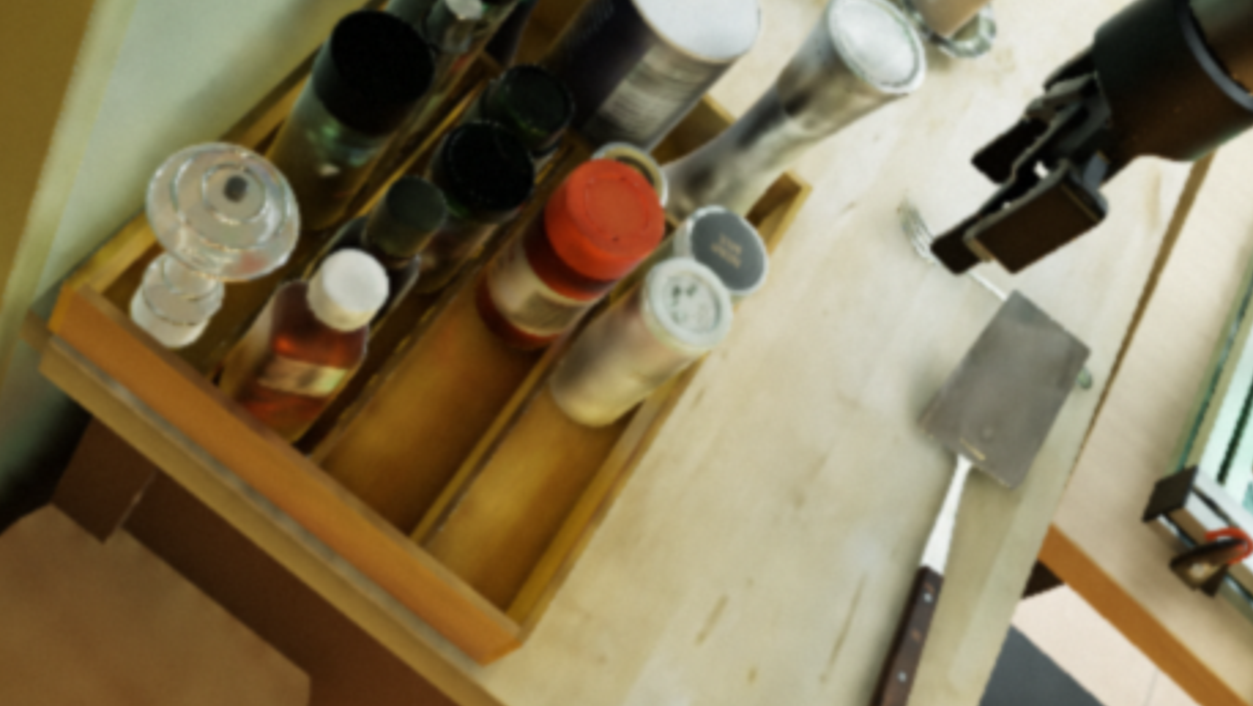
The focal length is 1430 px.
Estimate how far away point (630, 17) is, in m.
0.736
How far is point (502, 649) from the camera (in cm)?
68.3
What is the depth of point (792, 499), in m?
0.846
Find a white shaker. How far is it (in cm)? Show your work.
Pixel: (636, 365)
Endpoints: (588, 328), (643, 396)
Span in pixels = sqrt((643 - 588)^2 + (396 - 328)^2) = 87 px
Real span: about 4.6 cm
Depth = focal length * real span / span in pixels = 1430 * 4.6 / 87 = 75.6 cm
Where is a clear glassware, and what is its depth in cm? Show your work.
Pixel: (244, 206)
Endpoints: (147, 180), (238, 281)
Span in pixels = sqrt((238 - 147)^2 + (281 - 180)^2) = 136 px
Real span: about 5.5 cm
Depth = focal length * real span / span in pixels = 1430 * 5.5 / 136 = 57.8 cm
